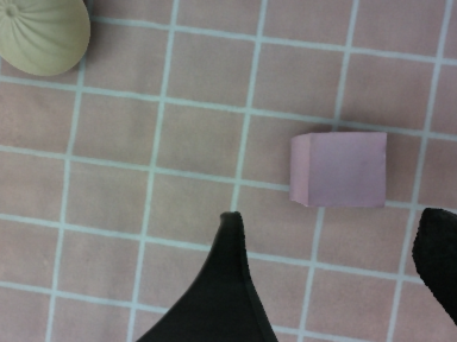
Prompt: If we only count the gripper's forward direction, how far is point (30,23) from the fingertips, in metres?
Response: 0.067 metres

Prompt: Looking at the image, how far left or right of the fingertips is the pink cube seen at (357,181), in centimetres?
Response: right 2.6 centimetres

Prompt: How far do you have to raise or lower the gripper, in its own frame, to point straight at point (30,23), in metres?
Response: up 0.063 metres

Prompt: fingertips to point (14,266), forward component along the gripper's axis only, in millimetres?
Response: 53 millimetres

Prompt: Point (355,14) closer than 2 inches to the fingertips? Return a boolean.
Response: false

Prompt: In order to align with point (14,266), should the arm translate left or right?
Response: left

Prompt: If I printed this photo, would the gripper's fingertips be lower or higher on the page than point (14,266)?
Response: higher

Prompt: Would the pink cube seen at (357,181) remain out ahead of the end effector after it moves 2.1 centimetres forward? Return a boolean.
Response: true

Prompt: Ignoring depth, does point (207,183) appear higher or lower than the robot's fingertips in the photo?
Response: higher

